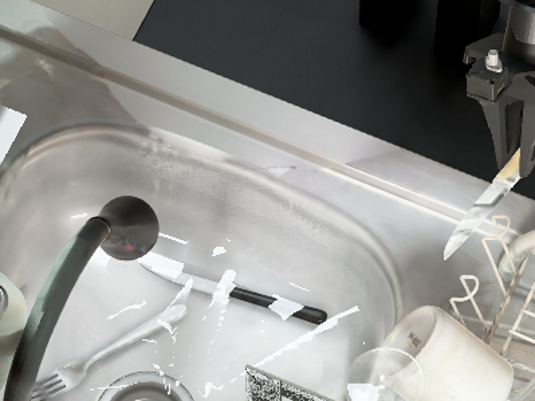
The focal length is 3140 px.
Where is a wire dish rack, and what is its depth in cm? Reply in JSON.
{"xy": [512, 268], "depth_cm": 279.6}
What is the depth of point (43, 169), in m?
2.94
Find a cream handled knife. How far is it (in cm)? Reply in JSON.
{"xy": [478, 213], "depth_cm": 254.3}
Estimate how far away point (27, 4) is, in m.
2.97
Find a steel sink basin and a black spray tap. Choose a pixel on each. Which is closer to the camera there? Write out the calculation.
Steel sink basin: pixel (338, 220), depth ≈ 290.0 cm
Black spray tap: pixel (133, 227), depth ≈ 254.9 cm
Comparison: 254.9 < 290.0
Answer: black spray tap
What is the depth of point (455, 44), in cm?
359.2
